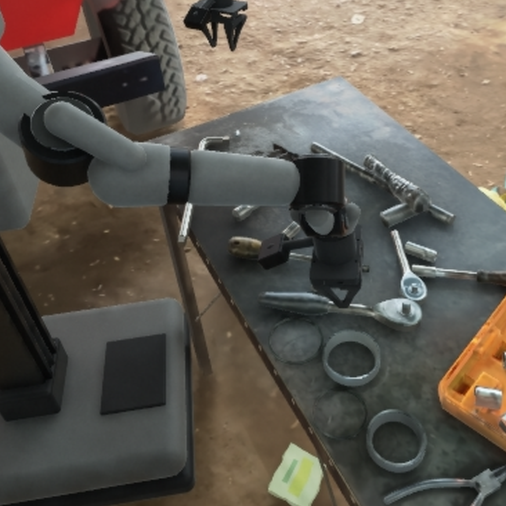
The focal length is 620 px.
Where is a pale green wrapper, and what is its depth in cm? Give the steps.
Location: (299, 484)
Endpoints: (286, 500), (310, 454)
Apparent size = sqrt((310 - 286)**2 + (500 - 454)**2) = 52 px
Actual size ~ 11.9 cm
Distance from the camera = focal length * actual size / apparent size = 620 * 11.9 / 52 = 141.9 cm
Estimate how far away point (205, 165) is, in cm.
66.1
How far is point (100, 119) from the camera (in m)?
0.654
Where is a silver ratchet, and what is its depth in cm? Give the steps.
Location: (390, 313)
Endpoints: (272, 307), (422, 316)
Apparent size = sqrt((422 - 272)**2 + (316 - 307)**2) = 150 px
Actual size ~ 22.5 cm
Distance from the camera = focal length * actual size / apparent size = 620 * 22.5 / 150 = 93.0 cm
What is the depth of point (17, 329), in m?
1.266
